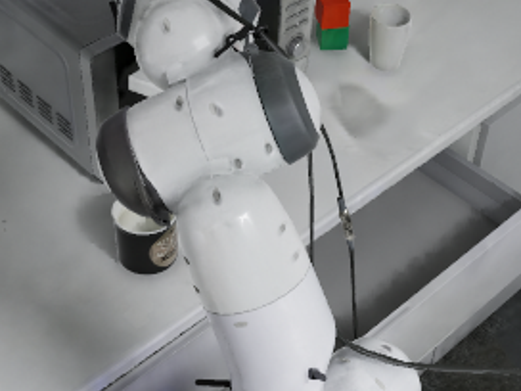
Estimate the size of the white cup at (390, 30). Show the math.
Real size ≈ 11.3 cm
Edge pixels: (390, 4), (390, 70)
Size in the image = 70 - 4 = 66 px
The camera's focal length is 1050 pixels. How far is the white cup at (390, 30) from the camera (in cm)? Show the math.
Depth = focal length × real size / size in the image = 1050 × 11.3 / 66 = 179.8 cm
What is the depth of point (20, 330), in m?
1.40
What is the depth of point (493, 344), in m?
2.58
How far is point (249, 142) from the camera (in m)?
0.95
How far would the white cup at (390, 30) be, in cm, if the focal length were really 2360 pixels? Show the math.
Depth = focal length × real size / size in the image = 2360 × 11.3 / 66 = 404.1 cm
